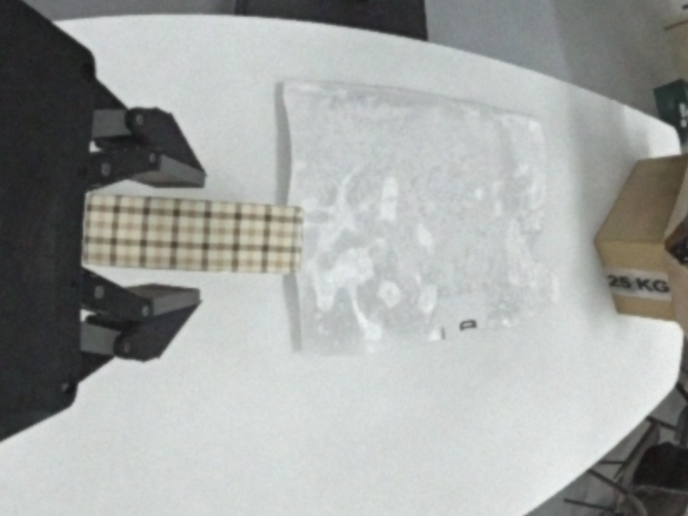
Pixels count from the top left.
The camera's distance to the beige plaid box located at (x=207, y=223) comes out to 15.9 centimetres.
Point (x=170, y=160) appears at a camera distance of 12.6 centimetres.
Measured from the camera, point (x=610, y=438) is 49.8 centimetres away.
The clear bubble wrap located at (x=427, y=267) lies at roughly 30.4 centimetres from the camera.
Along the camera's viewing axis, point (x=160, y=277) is 24.6 centimetres out.
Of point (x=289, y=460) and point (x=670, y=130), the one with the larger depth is point (x=670, y=130).
